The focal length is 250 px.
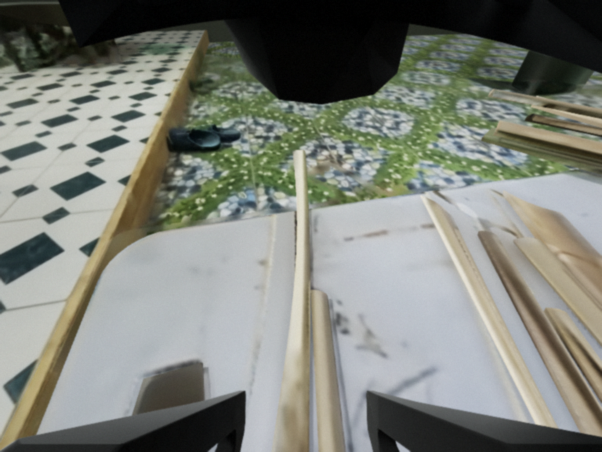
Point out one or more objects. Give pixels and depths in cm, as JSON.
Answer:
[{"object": "thin strip", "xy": [323, 378], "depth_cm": 12.7}, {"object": "long thin rod", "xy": [284, 435], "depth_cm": 11.2}, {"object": "brown slat", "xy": [516, 135], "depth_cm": 29.5}]

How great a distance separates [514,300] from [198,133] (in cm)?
182.7

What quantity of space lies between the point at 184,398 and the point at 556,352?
7.61 inches

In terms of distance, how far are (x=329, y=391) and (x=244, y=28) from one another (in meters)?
0.141

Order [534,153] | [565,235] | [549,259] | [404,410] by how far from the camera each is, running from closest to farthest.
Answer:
[404,410], [549,259], [565,235], [534,153]

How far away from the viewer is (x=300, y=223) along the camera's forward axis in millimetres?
209

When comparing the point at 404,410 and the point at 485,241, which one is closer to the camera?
the point at 404,410

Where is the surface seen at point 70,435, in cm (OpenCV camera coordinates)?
(-3.6, 3.3, 4.0)

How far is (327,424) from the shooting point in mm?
114

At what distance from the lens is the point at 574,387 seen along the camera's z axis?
0.407ft

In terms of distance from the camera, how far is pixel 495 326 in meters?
0.144

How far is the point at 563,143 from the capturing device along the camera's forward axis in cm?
27.7

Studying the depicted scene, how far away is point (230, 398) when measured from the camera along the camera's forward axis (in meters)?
0.081

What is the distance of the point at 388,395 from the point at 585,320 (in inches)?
5.85

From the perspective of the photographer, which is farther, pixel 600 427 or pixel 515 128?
pixel 515 128

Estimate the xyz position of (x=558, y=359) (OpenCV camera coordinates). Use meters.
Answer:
(0.135, 0.070, 0.133)

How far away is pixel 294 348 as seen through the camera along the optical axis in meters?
0.138

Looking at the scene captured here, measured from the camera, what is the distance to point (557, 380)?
12.9 centimetres
